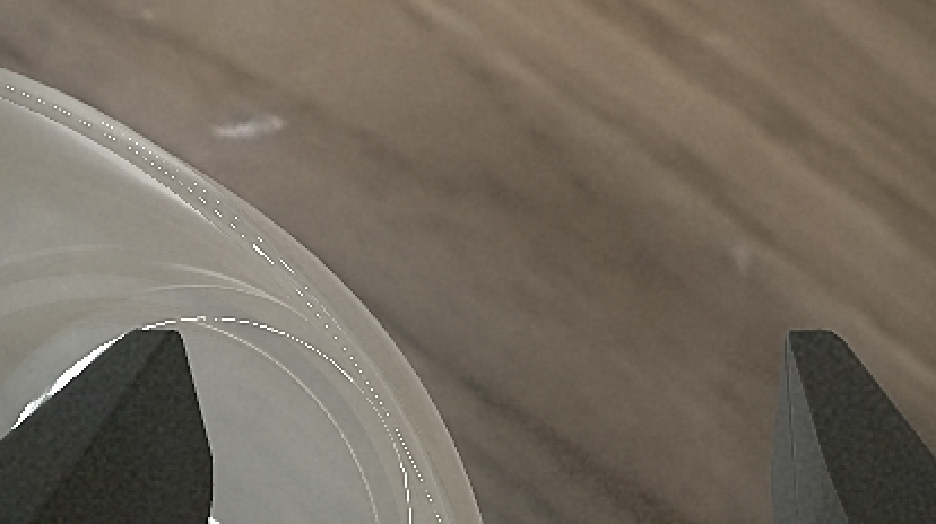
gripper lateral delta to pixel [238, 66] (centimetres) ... left 4
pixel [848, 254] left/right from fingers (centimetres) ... right 4
